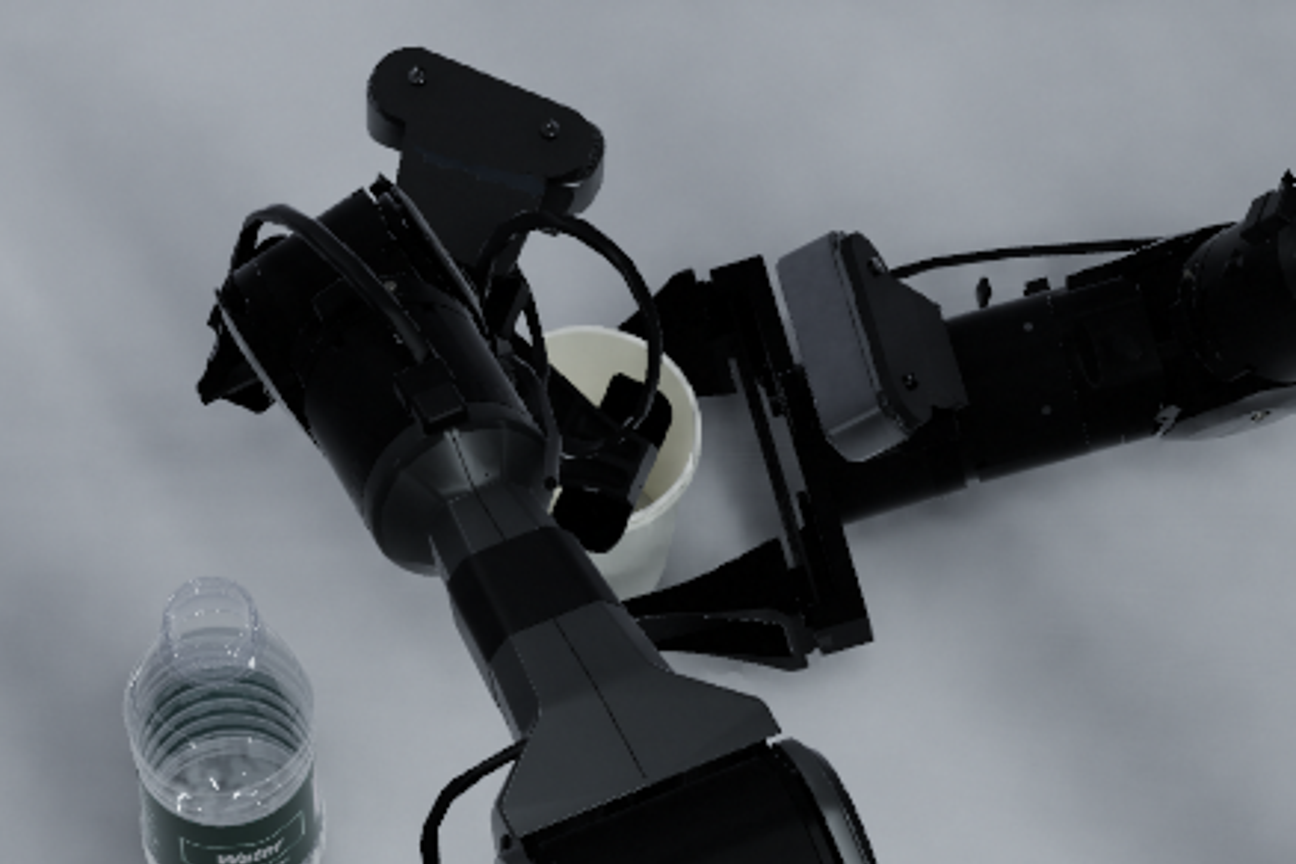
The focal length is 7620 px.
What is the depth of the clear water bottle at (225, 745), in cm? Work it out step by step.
Physical size ≈ 5.8 cm
Opposite edges: (133, 754), (313, 738)
Apparent size = √((313 - 133)² + (754 - 738)²) = 181 px
Depth = focal length · physical size / apparent size = 7620 · 5.8 / 181 = 244.2 cm
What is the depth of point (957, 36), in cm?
269.3
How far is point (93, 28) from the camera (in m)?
2.711
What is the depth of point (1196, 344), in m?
2.521
